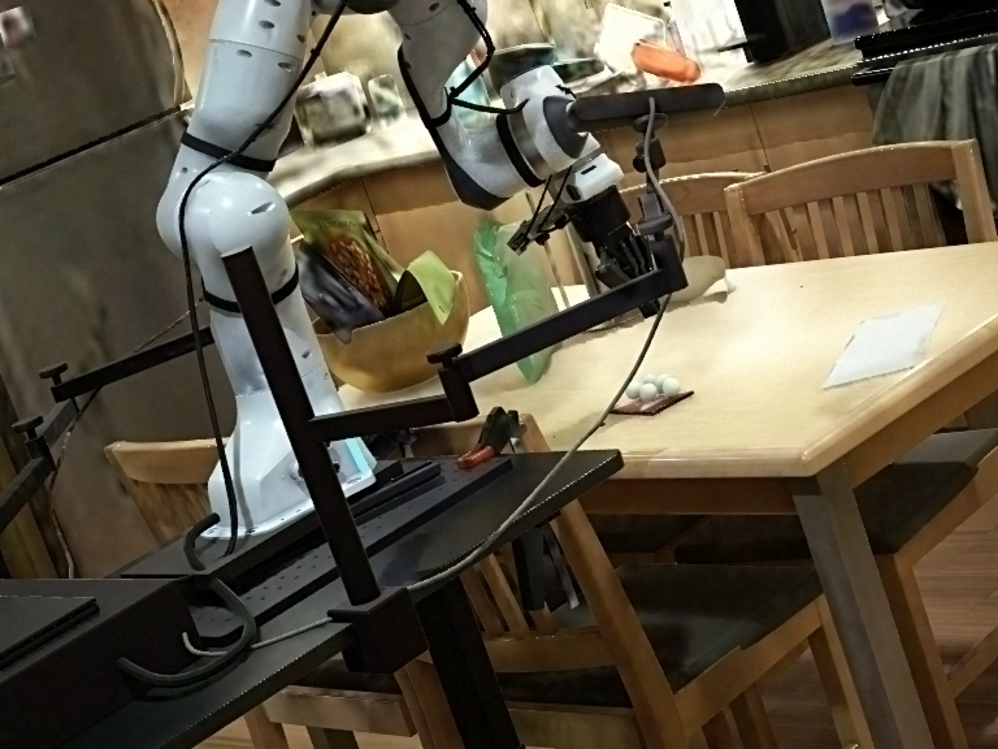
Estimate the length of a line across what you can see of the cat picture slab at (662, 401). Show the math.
Physical span ≈ 11.3 cm
Edge pixels: (613, 414), (692, 394)
Span in the image = √((692 - 613)² + (414 - 394)²) = 81 px
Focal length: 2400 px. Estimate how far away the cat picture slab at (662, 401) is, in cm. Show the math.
Distance from the camera = focal length × physical span / span in the image = 2400 × 11.3 / 81 = 334.8 cm
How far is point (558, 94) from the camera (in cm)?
306.4
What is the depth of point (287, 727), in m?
4.792
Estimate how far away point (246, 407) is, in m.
2.735
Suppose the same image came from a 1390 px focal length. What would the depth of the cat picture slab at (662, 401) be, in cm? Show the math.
Distance from the camera = focal length × physical span / span in the image = 1390 × 11.3 / 81 = 193.9 cm
